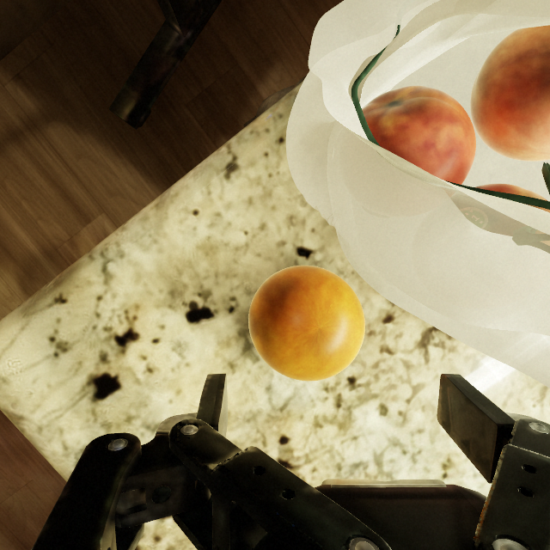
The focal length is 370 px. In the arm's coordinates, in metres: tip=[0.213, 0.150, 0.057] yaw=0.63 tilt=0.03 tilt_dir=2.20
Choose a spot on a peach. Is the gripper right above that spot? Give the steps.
Peach: pixel (520, 94)
Going straight down, the gripper lands at: (319, 362)
Gap right in the image ≈ 0.088 m
Gap up in the image ≈ 0.128 m
Image right, in the arm's axes = (cos(yaw), sin(yaw)) = (cos(0.63), sin(0.63)) = (0.808, 0.589)
Image up, in the arm's axes = (-sin(yaw), cos(yaw)) = (-0.589, 0.808)
Move = gap right × image right + gap up × image up = 0.088 × (0.808, 0.589) + 0.128 × (-0.589, 0.808) = (-0.004, 0.155) m
Goal = tip + move = (0.213, 0.150) + (-0.004, 0.155) = (0.209, 0.305) m
Distance to move = √((-0.004)² + 0.155²) = 0.155 m
Lined up (within 0.02 m)? 0.155 ≥ 0.02, so no
